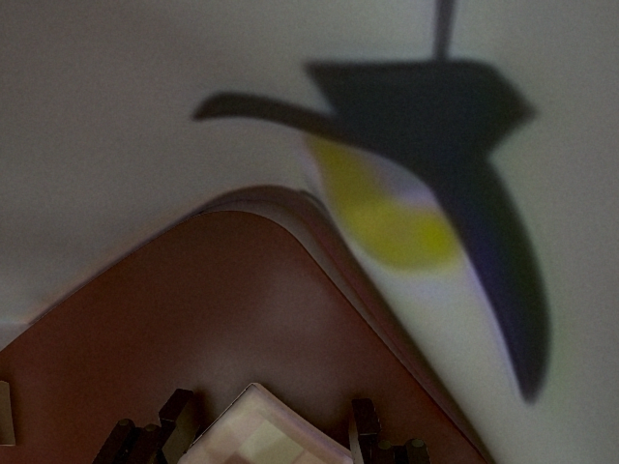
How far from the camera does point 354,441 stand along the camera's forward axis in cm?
7.3

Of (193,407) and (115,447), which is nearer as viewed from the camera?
(115,447)

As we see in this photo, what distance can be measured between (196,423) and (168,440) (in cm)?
2.4

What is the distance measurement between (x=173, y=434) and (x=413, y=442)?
3.00 inches

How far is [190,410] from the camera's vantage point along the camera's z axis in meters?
0.081

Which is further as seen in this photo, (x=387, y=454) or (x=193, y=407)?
(x=193, y=407)

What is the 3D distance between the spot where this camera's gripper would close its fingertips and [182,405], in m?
0.033

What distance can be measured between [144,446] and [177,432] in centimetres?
1.5

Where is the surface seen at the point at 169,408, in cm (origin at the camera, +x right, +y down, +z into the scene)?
(-4.9, 6.2, 7.5)

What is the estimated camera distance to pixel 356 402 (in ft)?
0.280

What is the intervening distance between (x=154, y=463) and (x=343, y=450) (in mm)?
65

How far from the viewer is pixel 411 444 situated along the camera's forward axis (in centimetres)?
6.2

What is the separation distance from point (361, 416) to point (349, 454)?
0.061 feet

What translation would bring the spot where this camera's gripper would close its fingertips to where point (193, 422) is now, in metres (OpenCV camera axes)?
(-0.030, 0.003, -0.005)

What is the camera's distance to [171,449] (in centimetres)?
6.2

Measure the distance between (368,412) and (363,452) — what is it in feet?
0.058

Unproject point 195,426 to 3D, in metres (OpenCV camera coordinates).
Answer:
(-0.045, 0.076, 0.083)

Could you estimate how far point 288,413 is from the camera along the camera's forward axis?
0.084 meters

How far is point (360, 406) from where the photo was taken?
8.3cm

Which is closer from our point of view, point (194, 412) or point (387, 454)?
point (387, 454)

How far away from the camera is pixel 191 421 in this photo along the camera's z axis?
0.081 meters

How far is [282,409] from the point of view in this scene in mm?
85

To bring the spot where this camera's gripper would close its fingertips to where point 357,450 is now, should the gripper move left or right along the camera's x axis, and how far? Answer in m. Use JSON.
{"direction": "right", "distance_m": 0.030}

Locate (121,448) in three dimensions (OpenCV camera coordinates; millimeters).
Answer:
(-56, 65, 51)
